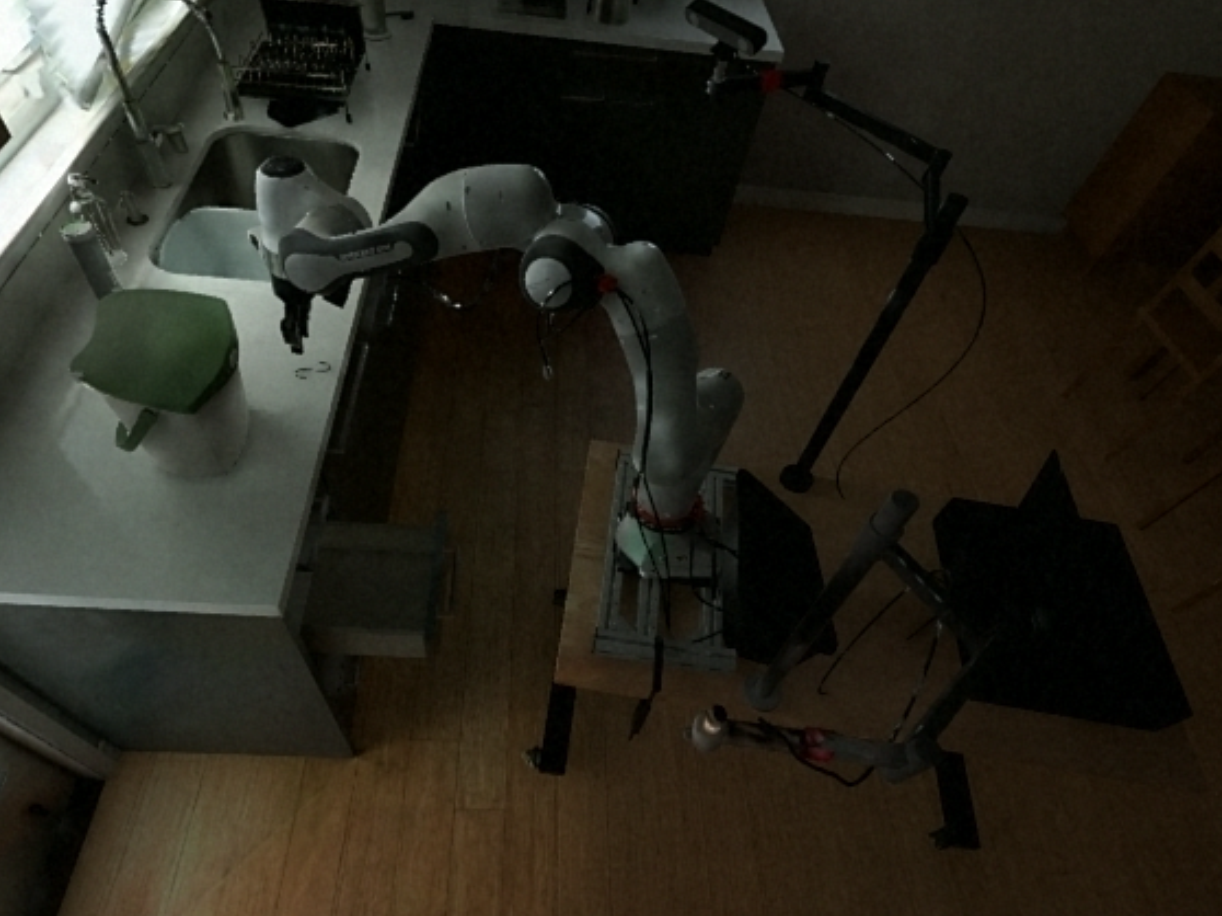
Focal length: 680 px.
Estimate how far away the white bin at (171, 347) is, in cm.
114.5
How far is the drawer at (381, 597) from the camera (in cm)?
146.8
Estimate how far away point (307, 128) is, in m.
1.928
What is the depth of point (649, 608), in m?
1.337
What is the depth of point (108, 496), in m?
1.189
